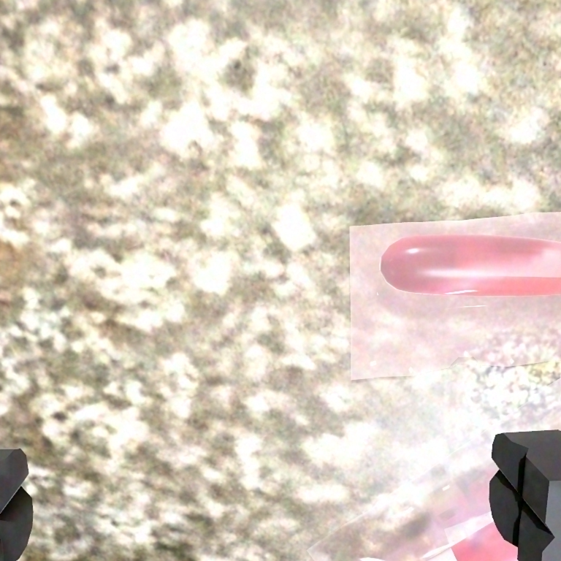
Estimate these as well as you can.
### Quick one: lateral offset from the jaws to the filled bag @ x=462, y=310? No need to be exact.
Right 6 cm

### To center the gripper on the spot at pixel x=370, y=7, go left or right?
Right

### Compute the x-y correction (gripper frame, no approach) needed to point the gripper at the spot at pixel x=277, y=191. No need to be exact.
Right 1 cm and up 5 cm

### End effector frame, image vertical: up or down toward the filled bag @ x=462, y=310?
Up

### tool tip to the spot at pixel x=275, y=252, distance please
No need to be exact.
9 cm

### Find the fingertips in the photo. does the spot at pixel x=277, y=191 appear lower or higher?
Higher

